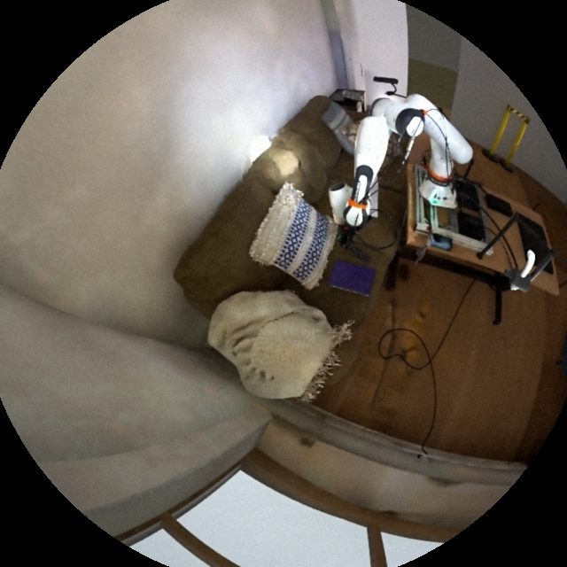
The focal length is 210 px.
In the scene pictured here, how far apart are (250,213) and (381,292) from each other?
1.116 metres

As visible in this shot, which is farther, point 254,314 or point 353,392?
point 353,392

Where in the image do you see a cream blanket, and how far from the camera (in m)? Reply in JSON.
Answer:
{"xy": [279, 330], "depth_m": 0.824}

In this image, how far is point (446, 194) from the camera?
2.418ft

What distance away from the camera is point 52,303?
0.455 m

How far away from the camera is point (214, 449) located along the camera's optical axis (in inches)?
15.95

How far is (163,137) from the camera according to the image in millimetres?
671

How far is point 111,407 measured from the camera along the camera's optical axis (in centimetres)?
32.5

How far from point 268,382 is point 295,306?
0.357 metres

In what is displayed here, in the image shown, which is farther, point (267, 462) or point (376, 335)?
point (376, 335)

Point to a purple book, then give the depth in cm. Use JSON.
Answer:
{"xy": [362, 282], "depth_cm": 104.8}

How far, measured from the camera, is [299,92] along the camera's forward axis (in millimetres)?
1338

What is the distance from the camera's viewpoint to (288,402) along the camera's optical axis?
120.7 centimetres

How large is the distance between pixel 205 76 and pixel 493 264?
1.726 metres

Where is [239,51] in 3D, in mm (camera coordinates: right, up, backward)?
(-261, 1377, -680)

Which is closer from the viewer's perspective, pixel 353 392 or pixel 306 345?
pixel 306 345

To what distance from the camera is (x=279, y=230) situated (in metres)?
0.979

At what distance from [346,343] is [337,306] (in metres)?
0.325

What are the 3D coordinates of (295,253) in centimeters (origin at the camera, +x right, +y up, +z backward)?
(5.9, 14.5, -102.3)
